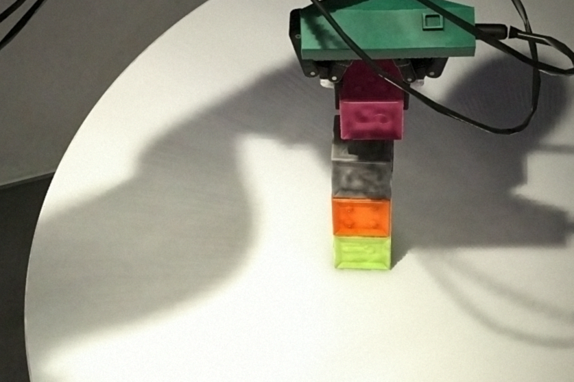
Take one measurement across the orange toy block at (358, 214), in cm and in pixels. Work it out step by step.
Real size ≈ 5.4 cm
Endpoints: (331, 214), (390, 216)
Size in the image = √((390 - 331)² + (216 - 214)²) = 59 px
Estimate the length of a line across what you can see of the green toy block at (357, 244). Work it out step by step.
Real size ≈ 5.4 cm
Endpoints: (333, 244), (390, 244)
Size in the image = 390 - 333 = 57 px
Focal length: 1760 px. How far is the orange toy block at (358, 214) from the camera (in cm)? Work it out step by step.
Depth = focal length · real size / size in the image = 1760 · 5.4 / 59 = 161.1 cm
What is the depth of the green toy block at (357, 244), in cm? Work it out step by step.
Depth = focal length · real size / size in the image = 1760 · 5.4 / 57 = 166.7 cm
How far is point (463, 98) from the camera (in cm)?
181.5
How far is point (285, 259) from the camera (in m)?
1.697
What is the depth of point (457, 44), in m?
1.337
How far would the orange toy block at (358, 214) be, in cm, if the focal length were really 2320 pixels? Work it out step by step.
Depth = focal length · real size / size in the image = 2320 · 5.4 / 59 = 212.3 cm
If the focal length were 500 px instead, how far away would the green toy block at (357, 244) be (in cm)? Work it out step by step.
Depth = focal length · real size / size in the image = 500 · 5.4 / 57 = 47.4 cm
